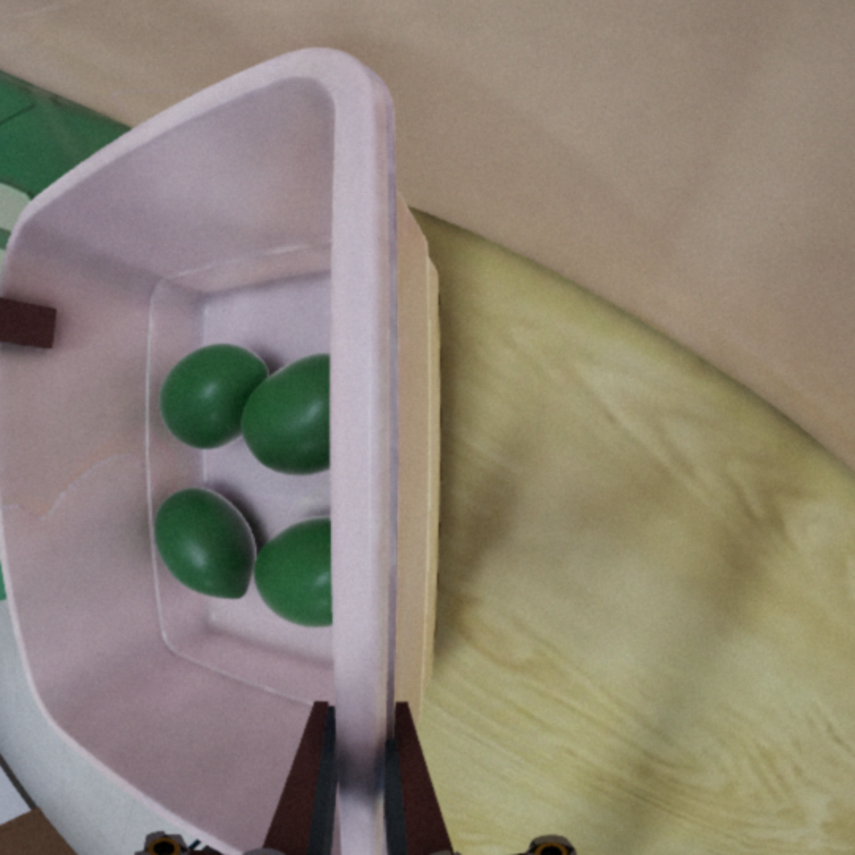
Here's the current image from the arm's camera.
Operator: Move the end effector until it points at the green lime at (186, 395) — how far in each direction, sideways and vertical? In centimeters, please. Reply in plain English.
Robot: Jog 9.2 cm left and 11.0 cm up.
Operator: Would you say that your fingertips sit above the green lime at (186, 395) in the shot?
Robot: No.
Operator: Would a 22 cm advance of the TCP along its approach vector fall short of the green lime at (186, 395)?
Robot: No
